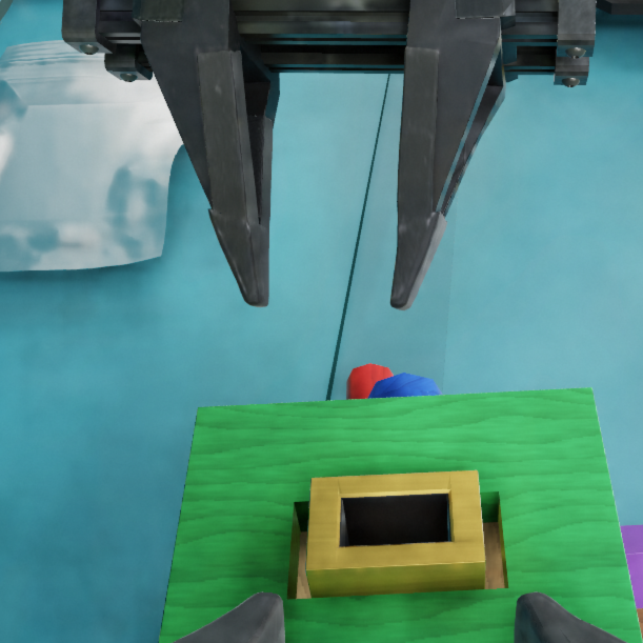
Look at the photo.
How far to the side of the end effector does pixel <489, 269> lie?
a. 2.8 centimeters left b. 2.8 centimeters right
b
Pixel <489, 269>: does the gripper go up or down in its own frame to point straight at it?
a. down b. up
a
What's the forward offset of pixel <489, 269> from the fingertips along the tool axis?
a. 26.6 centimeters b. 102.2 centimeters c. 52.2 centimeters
a
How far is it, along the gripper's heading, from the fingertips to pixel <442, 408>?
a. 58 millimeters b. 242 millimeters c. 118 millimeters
a
